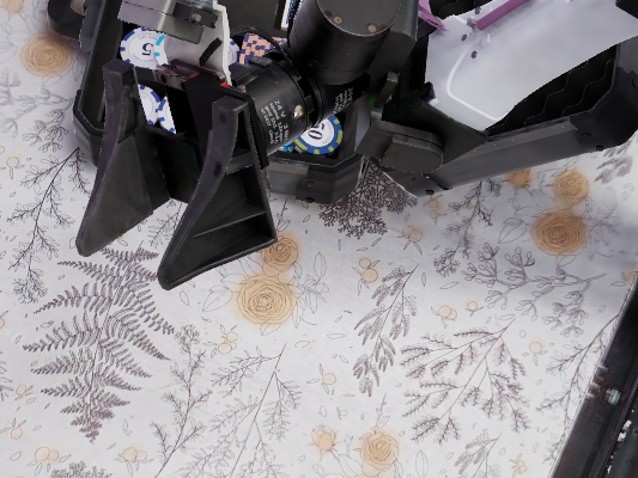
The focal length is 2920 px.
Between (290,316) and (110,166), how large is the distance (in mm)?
274

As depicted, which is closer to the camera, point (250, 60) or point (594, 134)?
point (250, 60)

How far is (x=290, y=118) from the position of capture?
1850 mm

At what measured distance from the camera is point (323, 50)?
71.81 inches

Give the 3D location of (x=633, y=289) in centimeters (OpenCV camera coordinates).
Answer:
(22.8, 3.7, 211.4)

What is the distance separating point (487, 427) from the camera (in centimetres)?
204.0

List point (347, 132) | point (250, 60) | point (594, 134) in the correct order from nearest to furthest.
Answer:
1. point (250, 60)
2. point (594, 134)
3. point (347, 132)

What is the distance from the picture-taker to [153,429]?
2.030m

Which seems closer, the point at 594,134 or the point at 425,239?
the point at 594,134

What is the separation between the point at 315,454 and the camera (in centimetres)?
202.4

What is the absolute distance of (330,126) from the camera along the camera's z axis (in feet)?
6.929

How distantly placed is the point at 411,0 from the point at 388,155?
0.364 feet

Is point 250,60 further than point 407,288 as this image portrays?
No

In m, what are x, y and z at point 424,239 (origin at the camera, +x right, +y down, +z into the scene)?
(0.076, 0.000, 2.116)

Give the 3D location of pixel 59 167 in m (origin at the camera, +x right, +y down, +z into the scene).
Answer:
(-0.190, -0.052, 2.137)

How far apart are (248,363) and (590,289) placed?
0.832 feet

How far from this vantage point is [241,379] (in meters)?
2.053

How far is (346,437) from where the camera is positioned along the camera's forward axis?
2.032 m

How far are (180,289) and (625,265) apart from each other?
1.056 feet

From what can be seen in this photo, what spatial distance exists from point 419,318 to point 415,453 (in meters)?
0.108

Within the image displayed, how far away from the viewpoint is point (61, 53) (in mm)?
2189

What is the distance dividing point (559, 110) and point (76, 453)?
16.08 inches

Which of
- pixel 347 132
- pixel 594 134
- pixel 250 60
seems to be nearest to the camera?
pixel 250 60
